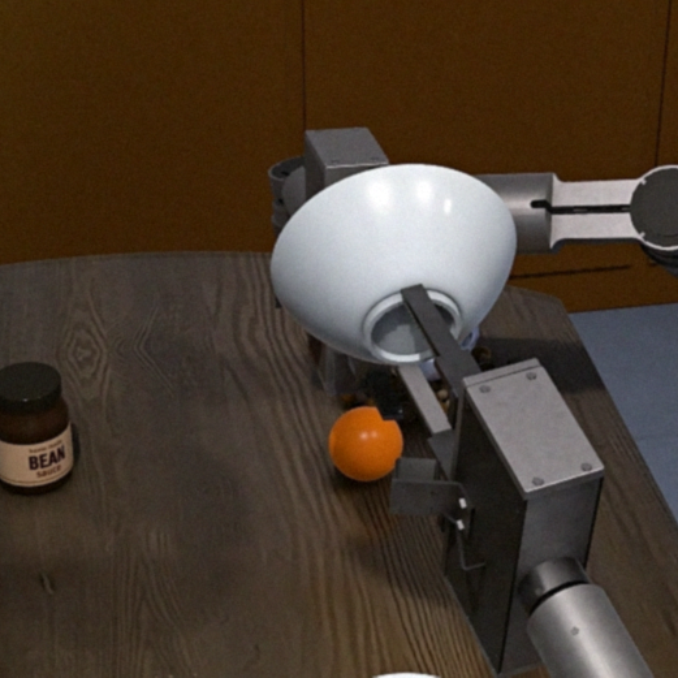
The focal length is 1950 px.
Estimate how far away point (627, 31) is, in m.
2.923
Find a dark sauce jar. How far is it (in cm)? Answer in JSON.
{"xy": [42, 456], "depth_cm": 147.9}
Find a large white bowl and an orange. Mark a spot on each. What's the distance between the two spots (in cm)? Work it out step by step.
Large white bowl: pixel (357, 276), depth ~ 107.7 cm
Orange: pixel (357, 436), depth ~ 149.6 cm
Difference across the image ~ 12.0 cm
Depth difference = 149.6 - 107.7 = 41.9 cm
Straight-line distance = sqrt(difference across the image**2 + depth difference**2) = sqrt(12.0**2 + 41.9**2) = 43.6 cm
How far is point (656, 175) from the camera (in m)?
1.395
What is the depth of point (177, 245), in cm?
293.0
